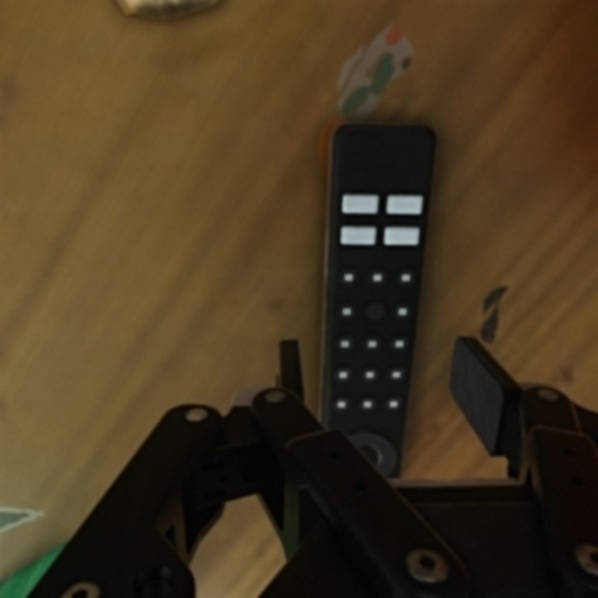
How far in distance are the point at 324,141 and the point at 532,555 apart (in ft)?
0.43

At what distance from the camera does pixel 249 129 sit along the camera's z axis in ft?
0.54

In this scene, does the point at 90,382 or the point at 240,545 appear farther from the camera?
the point at 240,545

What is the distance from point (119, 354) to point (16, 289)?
42 millimetres

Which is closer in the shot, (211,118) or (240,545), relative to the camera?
(211,118)

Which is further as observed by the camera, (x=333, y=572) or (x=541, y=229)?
(x=541, y=229)

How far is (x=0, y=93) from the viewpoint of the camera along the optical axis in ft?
0.52

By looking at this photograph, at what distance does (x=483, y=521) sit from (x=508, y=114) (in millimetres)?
133

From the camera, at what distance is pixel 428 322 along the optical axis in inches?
7.51

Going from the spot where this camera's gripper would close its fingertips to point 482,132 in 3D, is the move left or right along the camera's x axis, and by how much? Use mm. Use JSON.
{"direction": "right", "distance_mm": 36}

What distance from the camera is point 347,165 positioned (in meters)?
0.15

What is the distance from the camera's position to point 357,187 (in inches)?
6.14

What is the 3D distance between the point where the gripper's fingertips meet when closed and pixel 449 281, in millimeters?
42

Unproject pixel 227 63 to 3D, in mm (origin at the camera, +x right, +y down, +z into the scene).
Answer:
(-22, -73, 157)

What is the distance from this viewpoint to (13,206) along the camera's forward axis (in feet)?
0.55

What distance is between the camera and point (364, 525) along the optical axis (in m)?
0.08

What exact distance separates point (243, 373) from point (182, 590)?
0.403 ft

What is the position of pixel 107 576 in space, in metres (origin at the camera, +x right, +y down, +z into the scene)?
(-0.028, 0.041, 0.074)

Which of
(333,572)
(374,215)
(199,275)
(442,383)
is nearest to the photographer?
(333,572)

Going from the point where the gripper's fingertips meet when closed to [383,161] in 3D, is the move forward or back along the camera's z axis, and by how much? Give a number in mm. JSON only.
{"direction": "back", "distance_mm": 19}

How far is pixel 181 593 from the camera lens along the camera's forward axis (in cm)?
7.2

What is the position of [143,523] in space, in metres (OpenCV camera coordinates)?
(-0.026, 0.038, 0.084)

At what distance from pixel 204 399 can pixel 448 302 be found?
101mm

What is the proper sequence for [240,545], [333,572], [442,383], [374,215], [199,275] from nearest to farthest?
[333,572], [374,215], [199,275], [442,383], [240,545]

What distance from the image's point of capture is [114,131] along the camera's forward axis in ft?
0.53

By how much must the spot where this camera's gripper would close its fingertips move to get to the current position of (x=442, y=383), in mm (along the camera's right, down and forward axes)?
(32, 13, 27)

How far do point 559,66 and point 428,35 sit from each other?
4.4 centimetres
